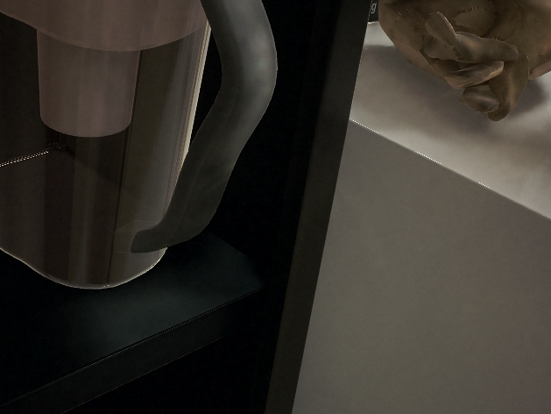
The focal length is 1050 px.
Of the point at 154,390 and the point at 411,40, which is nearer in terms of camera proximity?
the point at 411,40

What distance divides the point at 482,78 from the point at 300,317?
173 mm

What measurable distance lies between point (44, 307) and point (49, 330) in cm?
2.1

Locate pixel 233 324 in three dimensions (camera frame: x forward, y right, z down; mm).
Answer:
(612, -25, 68)

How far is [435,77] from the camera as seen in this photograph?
2.211ft

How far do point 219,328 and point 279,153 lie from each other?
107 mm

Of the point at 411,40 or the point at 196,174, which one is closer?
the point at 196,174

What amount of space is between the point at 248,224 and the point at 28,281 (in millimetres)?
138

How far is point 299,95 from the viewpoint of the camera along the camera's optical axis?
591 mm

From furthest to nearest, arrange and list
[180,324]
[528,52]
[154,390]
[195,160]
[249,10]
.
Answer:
[154,390] > [528,52] > [180,324] > [195,160] > [249,10]

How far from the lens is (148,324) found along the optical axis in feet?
1.882

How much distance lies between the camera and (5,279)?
59.4cm

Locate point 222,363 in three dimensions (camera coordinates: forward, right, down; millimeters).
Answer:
(699, -36, 104)

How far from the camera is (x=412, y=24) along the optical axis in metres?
0.640

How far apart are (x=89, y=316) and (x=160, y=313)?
39 millimetres

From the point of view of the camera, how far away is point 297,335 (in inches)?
24.63

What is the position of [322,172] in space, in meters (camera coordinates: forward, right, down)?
(0.572, 0.026, -0.019)

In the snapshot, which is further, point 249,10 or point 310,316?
point 310,316

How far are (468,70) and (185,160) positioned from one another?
6.89 inches

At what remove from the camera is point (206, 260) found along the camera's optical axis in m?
0.639

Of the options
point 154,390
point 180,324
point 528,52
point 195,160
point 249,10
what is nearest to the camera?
point 249,10

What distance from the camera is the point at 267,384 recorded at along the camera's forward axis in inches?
24.77

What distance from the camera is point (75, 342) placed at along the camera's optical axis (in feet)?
1.808
